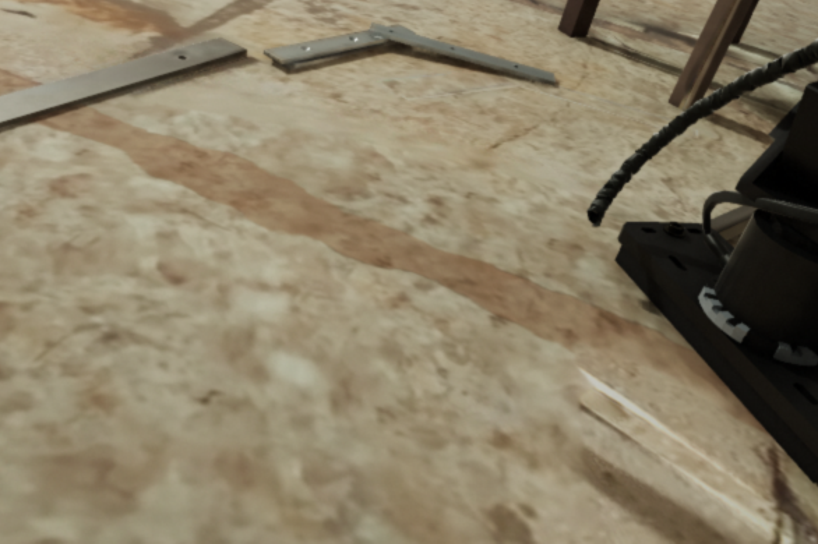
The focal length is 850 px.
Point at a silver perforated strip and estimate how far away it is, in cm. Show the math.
Location: (458, 55)
Edges: (370, 27), (555, 79)
Apparent span = sqrt((555 - 370)^2 + (79 - 27)^2) = 192 px
Real span: about 18.3 cm
Depth = focal length * real span / apparent span = 850 * 18.3 / 192 = 81.0 cm
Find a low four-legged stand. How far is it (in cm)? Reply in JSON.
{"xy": [725, 23], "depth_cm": 76.1}
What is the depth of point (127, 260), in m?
0.47
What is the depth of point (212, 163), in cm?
57.1
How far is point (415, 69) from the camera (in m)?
0.78
